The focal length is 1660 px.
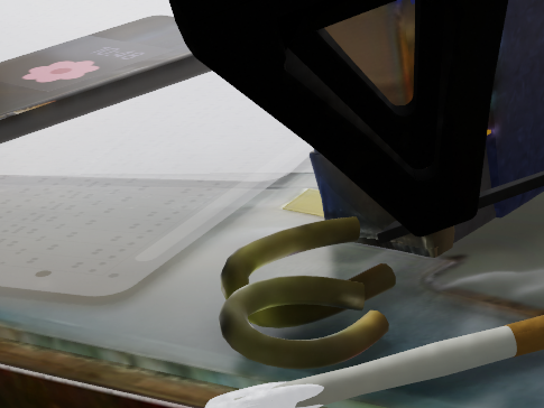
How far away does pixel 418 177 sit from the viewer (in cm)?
35.3

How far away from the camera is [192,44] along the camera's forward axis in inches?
12.43

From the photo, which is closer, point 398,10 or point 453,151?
point 453,151

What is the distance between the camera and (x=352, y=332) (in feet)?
1.397

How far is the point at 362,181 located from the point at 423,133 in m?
0.038

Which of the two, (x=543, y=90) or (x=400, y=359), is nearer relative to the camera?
(x=400, y=359)

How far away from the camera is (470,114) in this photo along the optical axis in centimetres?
34.2

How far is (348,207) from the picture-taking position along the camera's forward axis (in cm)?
50.2

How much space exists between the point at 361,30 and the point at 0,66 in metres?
0.268

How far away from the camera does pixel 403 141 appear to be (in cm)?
38.3

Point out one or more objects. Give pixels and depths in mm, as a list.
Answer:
- green handled scissors (246, 340): 416 mm

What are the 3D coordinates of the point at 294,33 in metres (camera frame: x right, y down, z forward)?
(0.004, -0.033, 0.323)

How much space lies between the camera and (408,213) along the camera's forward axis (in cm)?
35.7

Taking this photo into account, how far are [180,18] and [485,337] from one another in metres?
0.138

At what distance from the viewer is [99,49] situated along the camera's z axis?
70.9 centimetres

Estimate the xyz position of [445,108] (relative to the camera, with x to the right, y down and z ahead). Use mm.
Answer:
(36, -20, 341)

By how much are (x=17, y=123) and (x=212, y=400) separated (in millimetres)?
260

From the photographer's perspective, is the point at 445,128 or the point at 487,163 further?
the point at 487,163
